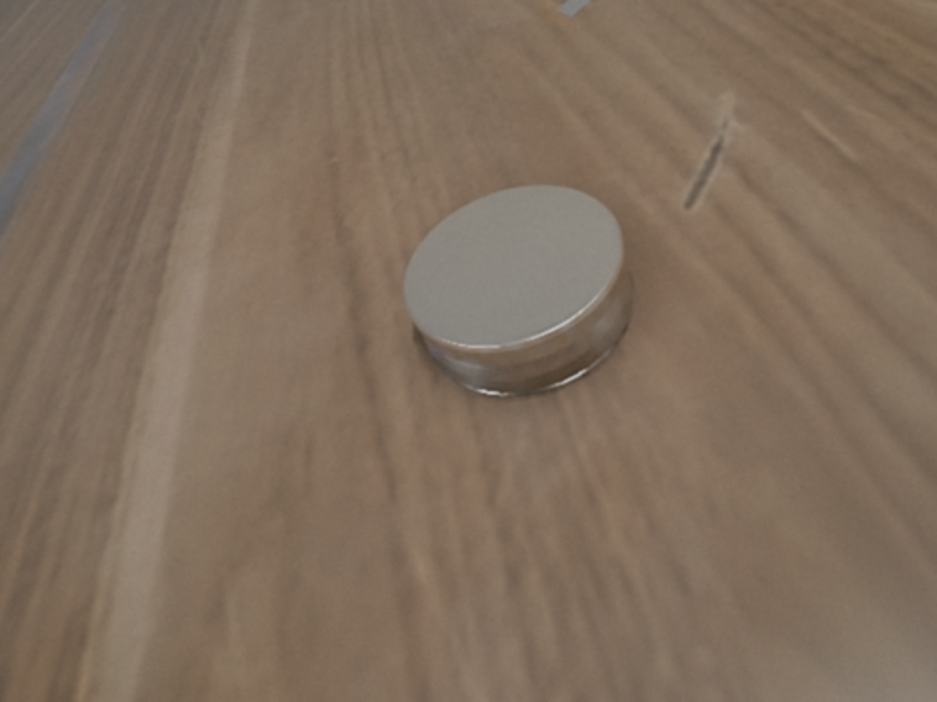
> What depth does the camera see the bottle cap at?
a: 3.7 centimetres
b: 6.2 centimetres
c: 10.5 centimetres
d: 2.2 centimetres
c: 10.5 centimetres
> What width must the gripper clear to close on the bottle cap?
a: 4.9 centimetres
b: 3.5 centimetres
b: 3.5 centimetres
